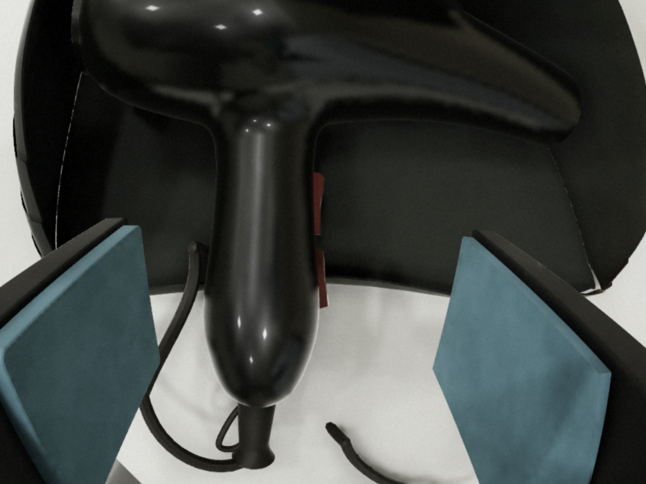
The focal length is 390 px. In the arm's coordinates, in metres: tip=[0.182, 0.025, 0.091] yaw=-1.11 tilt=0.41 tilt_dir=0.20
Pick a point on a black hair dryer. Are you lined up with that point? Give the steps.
Black hair dryer: at (382, 36)
Where the gripper would land: (276, 285)
Gap right in the picture ≈ 0.028 m
Gap up in the picture ≈ 0.079 m
Picture right, in the arm's axes = (cos(yaw), sin(yaw)) = (cos(-1.11), sin(-1.11)) = (0.445, -0.896)
Picture up, in the arm's axes = (-sin(yaw), cos(yaw)) = (0.896, 0.445)
Move = gap right · picture right + gap up · picture up = 0.028 · (0.445, -0.896) + 0.079 · (0.896, 0.445) = (0.083, 0.010) m
Target = tip + move = (0.182, 0.025) + (0.083, 0.010) = (0.265, 0.035) m
Length of the move = √(0.083² + 0.010²) = 0.084 m
Lined up (within 0.02 m)? 0.084 ≥ 0.02, so no
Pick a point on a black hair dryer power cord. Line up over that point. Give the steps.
Black hair dryer power cord: at (152, 422)
Where the gripper would land: (276, 285)
Gap right in the picture ≈ -0.045 m
Gap up in the picture ≈ -0.054 m
Picture right, in the arm's axes = (cos(yaw), sin(yaw)) = (cos(-1.11), sin(-1.11)) = (0.445, -0.896)
Picture up, in the arm's axes = (-sin(yaw), cos(yaw)) = (0.896, 0.445)
Move = gap right · picture right + gap up · picture up = -0.045 · (0.445, -0.896) + (-0.054) · (0.896, 0.445) = (-0.068, 0.016) m
Target = tip + move = (0.182, 0.025) + (-0.068, 0.016) = (0.114, 0.041) m
Length of the move = √((-0.068)² + 0.016²) = 0.070 m
Lined up before moving (within 0.02 m)? 0.070 ≥ 0.02, so no
